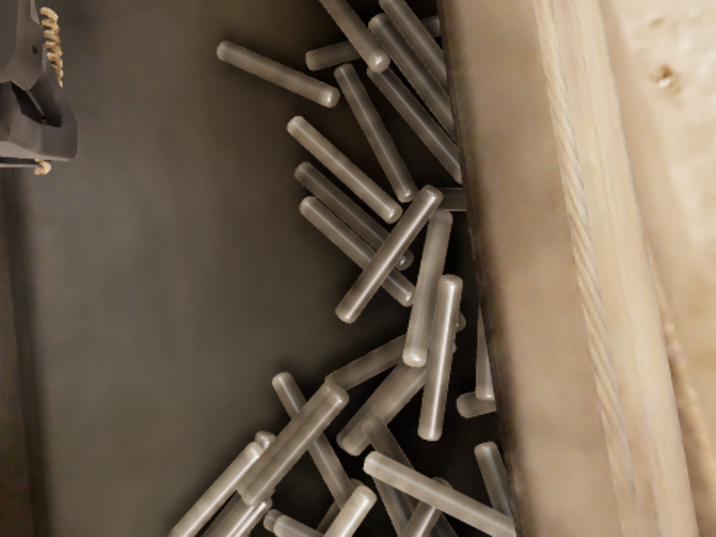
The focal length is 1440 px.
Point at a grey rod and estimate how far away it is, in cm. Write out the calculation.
Position in the image: (414, 211)
Edge pixels: (342, 318), (436, 188)
Span in the image = sqrt((436 - 342)**2 + (318 - 188)**2) = 160 px
True span ~ 5.4 cm
Distance = focal length * true span / span in the image = 1440 * 5.4 / 160 = 48.6 cm
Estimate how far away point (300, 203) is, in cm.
51.2
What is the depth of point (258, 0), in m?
0.535
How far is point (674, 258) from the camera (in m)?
0.439
